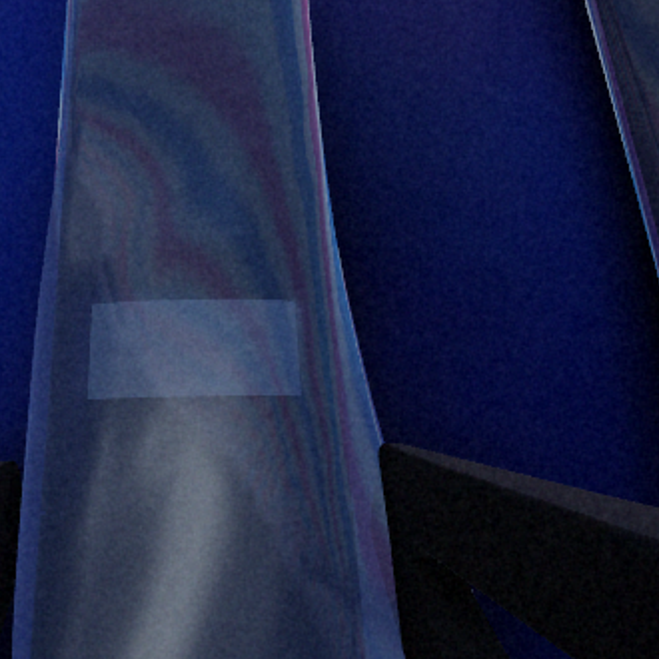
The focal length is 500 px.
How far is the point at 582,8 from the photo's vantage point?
0.397 ft

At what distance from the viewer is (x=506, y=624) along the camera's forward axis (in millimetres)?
80

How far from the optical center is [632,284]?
0.103 metres

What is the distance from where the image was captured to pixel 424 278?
94mm

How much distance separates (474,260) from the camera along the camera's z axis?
0.097 m

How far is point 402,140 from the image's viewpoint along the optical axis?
0.101 m

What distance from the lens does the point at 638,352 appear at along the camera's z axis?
99 mm

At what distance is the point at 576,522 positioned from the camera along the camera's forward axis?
0.122 feet

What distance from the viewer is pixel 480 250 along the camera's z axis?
0.098 m

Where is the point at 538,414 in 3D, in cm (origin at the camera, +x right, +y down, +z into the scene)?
(3.0, 1.4, 9.1)

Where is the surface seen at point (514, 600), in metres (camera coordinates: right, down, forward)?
(0.012, 0.021, 0.043)
